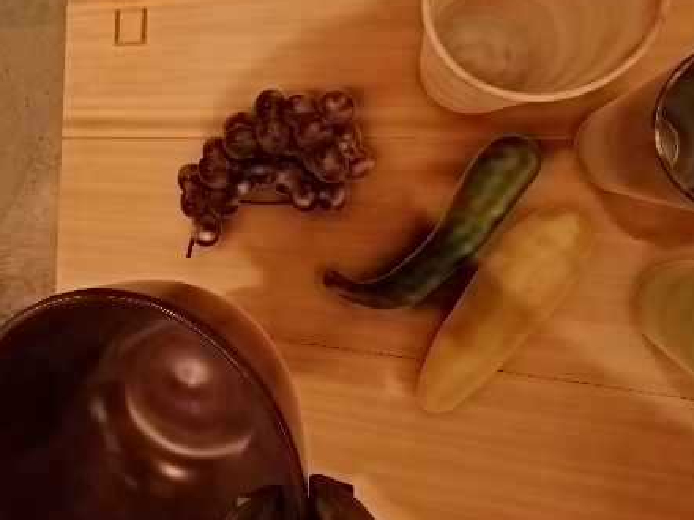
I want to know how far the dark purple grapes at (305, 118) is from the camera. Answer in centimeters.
20.8 cm
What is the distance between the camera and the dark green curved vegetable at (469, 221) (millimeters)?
228 mm
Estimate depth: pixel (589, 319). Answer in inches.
10.6 in
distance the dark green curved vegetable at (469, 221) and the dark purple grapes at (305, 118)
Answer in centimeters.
11.4 cm
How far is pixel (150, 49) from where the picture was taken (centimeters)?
22.9 cm
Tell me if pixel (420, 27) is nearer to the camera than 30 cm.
yes
